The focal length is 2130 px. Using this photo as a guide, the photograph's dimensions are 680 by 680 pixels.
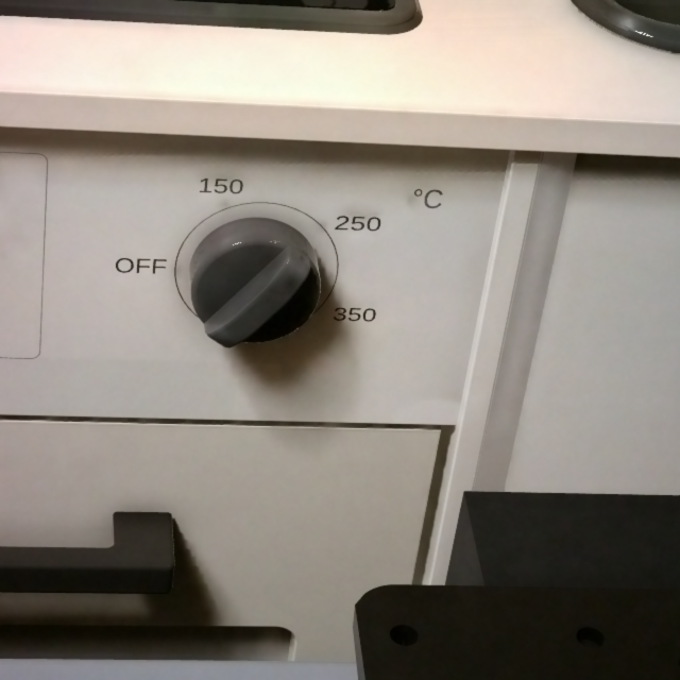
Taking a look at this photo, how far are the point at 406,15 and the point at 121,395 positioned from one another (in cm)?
15.1

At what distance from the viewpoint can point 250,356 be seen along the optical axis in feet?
2.220

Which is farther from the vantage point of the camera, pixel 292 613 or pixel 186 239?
pixel 292 613

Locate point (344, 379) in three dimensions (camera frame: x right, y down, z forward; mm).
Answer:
(2, 13, 687)

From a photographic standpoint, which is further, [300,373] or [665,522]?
[300,373]

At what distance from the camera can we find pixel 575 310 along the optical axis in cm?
67.8

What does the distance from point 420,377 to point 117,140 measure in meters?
0.133

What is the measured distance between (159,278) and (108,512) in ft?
0.325

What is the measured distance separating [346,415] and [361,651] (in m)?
0.261

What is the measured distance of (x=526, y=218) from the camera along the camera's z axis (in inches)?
25.55

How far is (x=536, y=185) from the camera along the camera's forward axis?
0.642 metres

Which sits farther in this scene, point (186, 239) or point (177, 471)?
point (177, 471)

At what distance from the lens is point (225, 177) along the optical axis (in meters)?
0.634

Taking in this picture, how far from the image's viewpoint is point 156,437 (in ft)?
2.279

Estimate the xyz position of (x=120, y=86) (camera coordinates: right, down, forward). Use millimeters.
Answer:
(-63, -72, 606)

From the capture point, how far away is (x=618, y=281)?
0.673m

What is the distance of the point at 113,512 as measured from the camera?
28.07 inches
